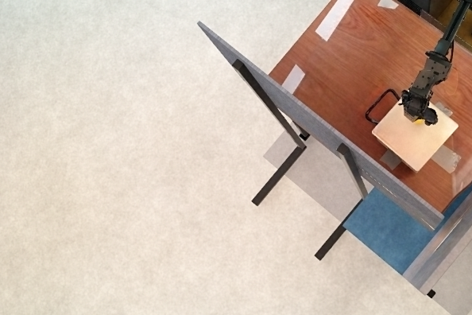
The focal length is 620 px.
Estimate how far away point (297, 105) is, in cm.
129.9
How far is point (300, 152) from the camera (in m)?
2.224
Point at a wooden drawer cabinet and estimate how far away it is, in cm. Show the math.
Pixel: (412, 138)
Edges: (374, 136), (450, 136)
Apparent span = 450 - 374 = 76 px
Real span ≈ 17.5 cm
Depth = focal length × real span / apparent span = 620 × 17.5 / 76 = 142.8 cm
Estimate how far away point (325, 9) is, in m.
1.628
